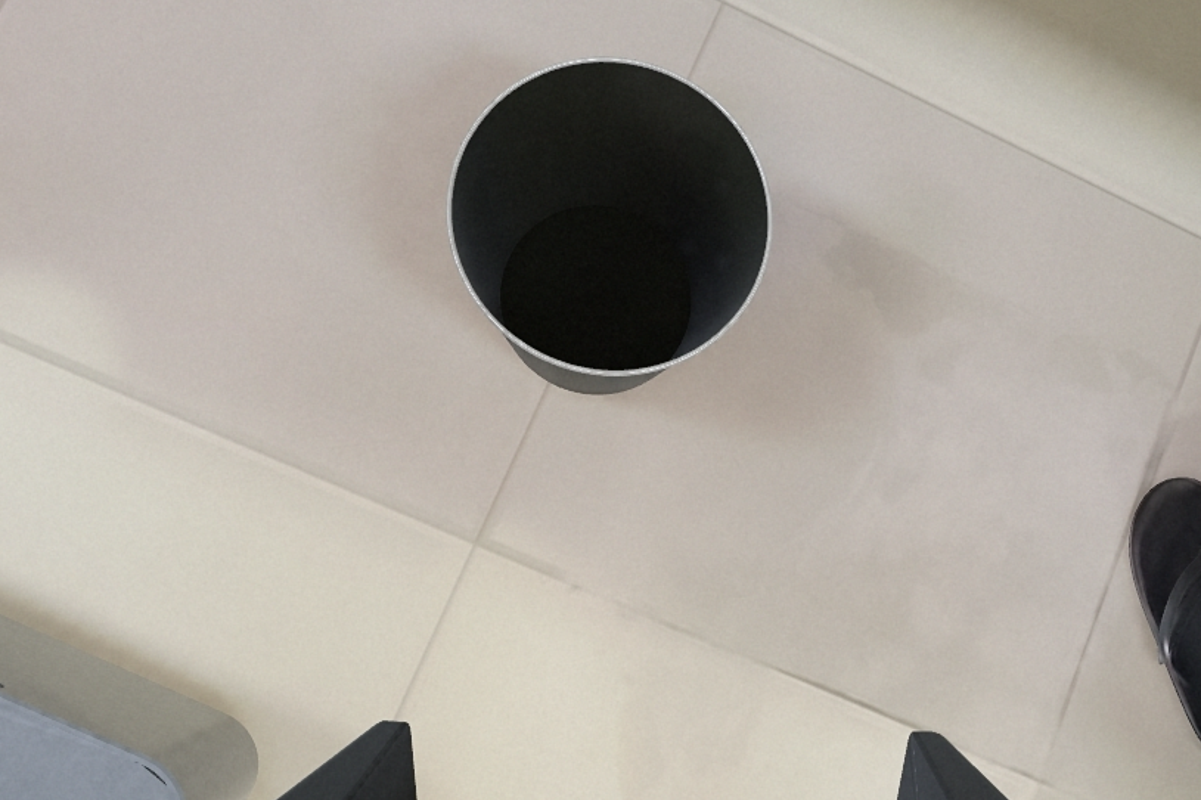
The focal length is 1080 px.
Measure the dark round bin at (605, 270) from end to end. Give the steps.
Real size ≈ 27.9 cm
Endpoints: (518, 79), (700, 352)
Size in pixels = √((700 − 518)² + (352 − 79)²) = 328 px
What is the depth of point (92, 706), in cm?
79.7
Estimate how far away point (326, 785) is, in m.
0.091
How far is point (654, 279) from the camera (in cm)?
107.9
